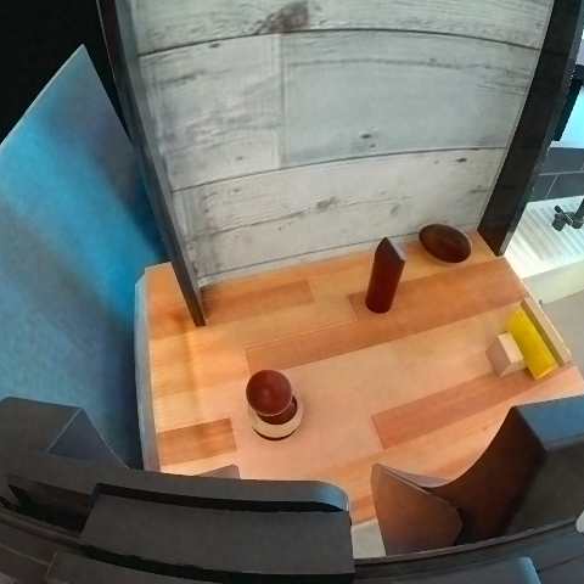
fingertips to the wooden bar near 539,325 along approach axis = 14.0 centimetres
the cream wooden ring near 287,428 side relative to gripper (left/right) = left
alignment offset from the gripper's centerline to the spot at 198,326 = 9.9 centimetres left / 3.1 centimetres down
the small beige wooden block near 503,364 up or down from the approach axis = down
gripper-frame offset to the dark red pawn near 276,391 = 1.8 centimetres left / 1.6 centimetres down / 8.0 centimetres forward
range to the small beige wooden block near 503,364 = 29.5 centimetres
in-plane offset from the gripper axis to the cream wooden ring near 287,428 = 1.3 centimetres left / 6.1 centimetres down
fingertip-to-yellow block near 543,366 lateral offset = 20.2 centimetres right
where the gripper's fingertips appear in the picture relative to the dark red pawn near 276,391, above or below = below
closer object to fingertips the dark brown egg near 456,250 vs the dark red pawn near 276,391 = the dark red pawn
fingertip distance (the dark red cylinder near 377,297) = 20.6 centimetres
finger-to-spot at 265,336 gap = 19.2 centimetres
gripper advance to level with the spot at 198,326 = 19.2 centimetres
